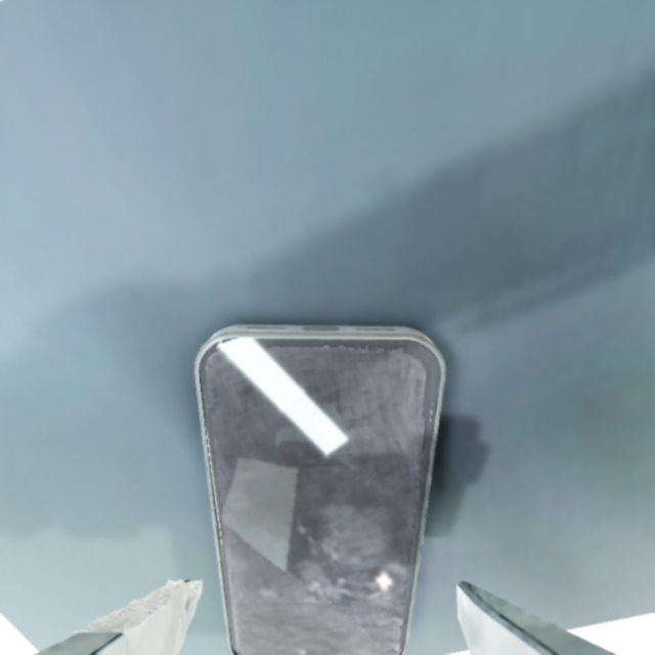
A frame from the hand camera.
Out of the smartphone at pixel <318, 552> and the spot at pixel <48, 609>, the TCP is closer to the smartphone.
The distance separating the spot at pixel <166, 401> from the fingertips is 8.7 cm.
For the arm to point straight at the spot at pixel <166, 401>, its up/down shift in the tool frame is 6.3 cm up.
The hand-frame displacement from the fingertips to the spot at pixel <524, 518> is 8.5 cm right, 1.0 cm up and 2.9 cm forward.
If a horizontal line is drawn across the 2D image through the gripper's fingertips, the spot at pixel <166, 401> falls above it.
